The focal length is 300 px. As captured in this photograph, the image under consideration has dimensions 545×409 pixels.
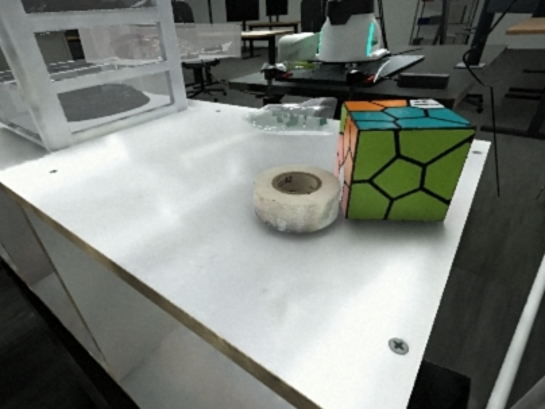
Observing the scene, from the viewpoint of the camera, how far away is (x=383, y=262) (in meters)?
0.162

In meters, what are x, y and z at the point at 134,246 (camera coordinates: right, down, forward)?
(-0.083, 0.025, 0.172)

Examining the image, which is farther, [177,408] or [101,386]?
[101,386]

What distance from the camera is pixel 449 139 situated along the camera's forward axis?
6.49 inches

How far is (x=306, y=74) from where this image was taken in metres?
0.868

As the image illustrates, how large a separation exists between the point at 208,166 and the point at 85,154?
139 mm

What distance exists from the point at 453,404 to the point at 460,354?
0.394 m

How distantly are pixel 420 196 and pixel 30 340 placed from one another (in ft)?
4.363

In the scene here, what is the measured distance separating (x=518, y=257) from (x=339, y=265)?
5.094 feet

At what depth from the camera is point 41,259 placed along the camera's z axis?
536mm

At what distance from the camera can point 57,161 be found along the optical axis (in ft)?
0.925

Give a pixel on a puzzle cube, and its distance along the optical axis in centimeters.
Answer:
[390, 166], 17.4 centimeters

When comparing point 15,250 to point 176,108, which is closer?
point 176,108

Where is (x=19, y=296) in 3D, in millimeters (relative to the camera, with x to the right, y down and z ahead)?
(-1054, 382, 1150)

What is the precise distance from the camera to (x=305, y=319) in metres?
0.131

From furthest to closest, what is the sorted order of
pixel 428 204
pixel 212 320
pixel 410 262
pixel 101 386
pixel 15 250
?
pixel 15 250
pixel 101 386
pixel 428 204
pixel 410 262
pixel 212 320

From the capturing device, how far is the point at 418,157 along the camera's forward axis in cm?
17.0

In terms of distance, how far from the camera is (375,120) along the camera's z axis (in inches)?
6.88
